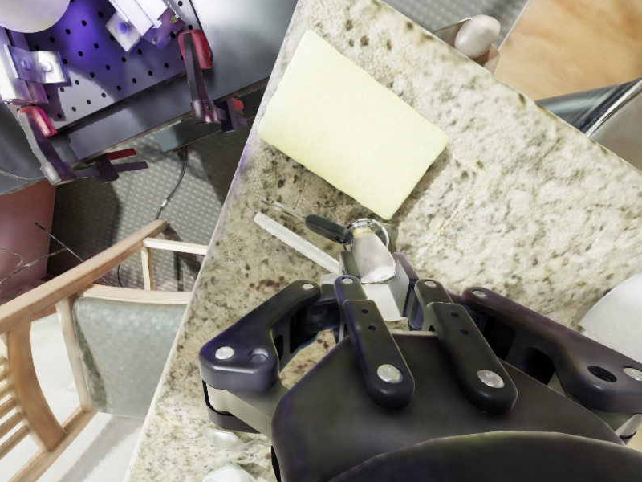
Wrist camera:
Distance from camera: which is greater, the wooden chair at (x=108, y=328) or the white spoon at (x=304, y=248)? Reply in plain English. That's the wooden chair.
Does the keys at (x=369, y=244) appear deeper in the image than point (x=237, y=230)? no
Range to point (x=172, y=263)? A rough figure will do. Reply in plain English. The camera is 128 cm from point (x=172, y=263).
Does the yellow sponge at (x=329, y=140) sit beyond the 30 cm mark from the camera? no
